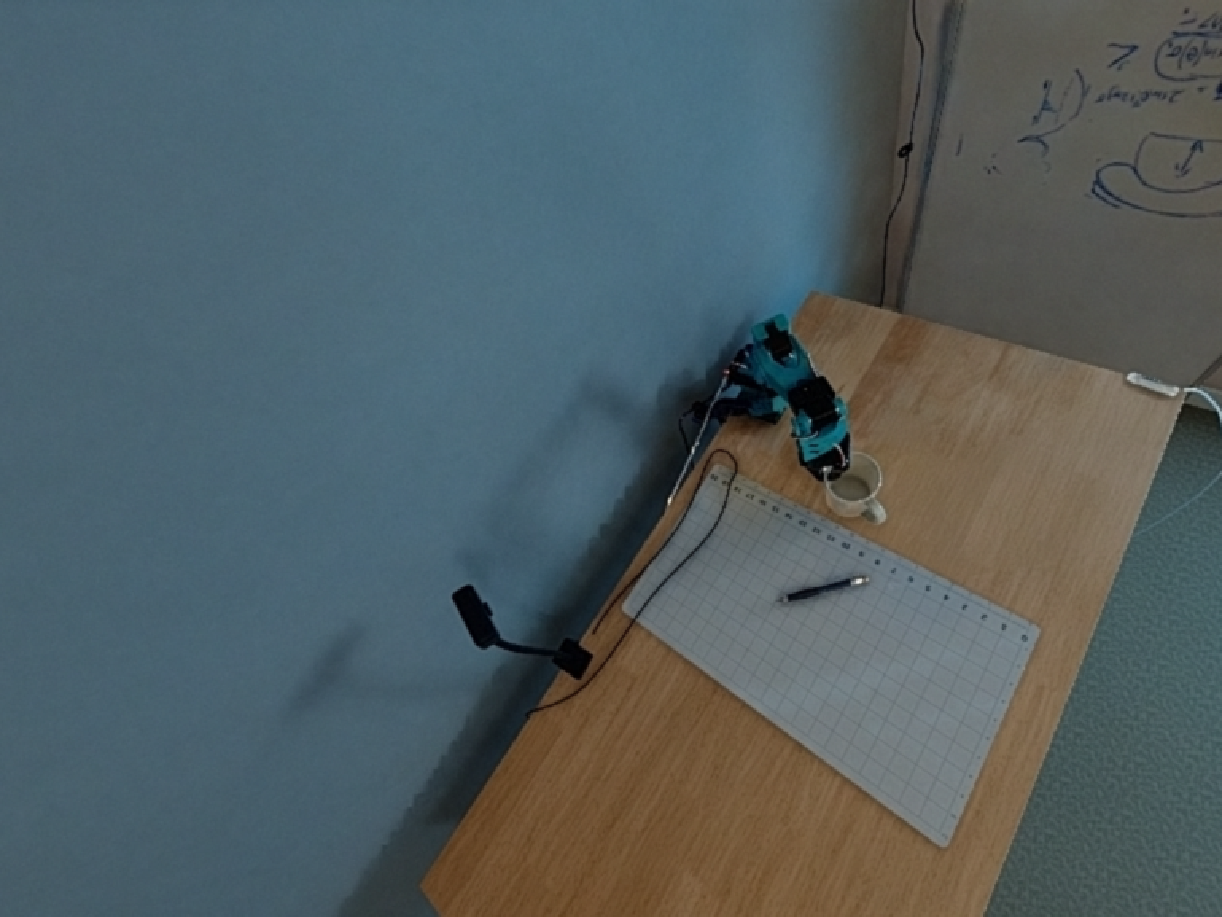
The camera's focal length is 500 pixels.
**What would you say the width of the grey cutting mat located at (898, 717) is? In inches, please. Leave out the unit.**
12.0

**Please give distance of the white mug located at (866, 472) from the grey cutting mat located at (898, 717). In inches, please. Leave out the unit.**
13.3

